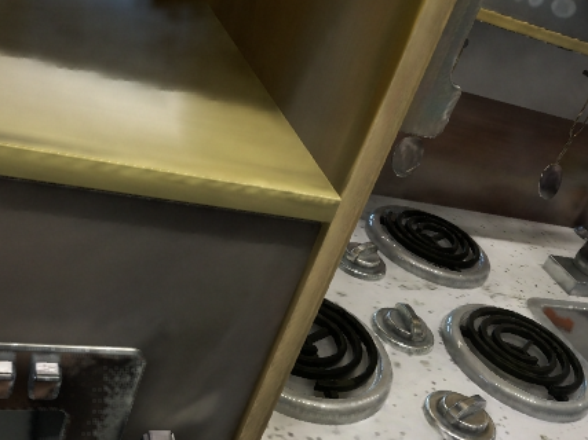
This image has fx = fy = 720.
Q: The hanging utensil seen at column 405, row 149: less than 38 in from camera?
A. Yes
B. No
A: A
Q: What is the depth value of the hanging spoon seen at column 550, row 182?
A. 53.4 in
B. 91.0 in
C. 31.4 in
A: C
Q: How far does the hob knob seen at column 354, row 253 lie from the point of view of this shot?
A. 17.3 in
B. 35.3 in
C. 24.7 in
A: C
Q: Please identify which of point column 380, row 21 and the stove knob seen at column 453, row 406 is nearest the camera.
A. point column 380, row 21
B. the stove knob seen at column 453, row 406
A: A
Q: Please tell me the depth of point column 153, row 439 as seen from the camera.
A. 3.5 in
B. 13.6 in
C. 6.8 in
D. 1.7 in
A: B
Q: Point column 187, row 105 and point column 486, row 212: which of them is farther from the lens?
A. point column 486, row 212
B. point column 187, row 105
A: A
